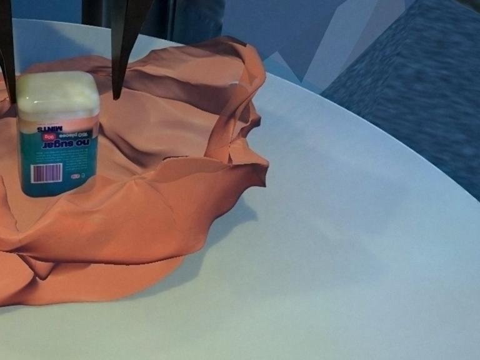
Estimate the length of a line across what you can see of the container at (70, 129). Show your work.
Actual span: about 6.0 cm
Edge pixels: (16, 135), (98, 132)
Apparent span = sqrt((98 - 16)^2 + (135 - 132)^2) = 82 px
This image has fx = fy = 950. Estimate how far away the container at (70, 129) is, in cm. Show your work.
Depth = focal length * actual span / apparent span = 950 * 6.0 / 82 = 69.5 cm
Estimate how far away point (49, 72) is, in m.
0.691
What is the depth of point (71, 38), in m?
0.893
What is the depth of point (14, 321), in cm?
65.0
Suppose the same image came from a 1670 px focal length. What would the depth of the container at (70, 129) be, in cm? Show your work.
Depth = focal length * actual span / apparent span = 1670 * 6.0 / 82 = 122.2 cm
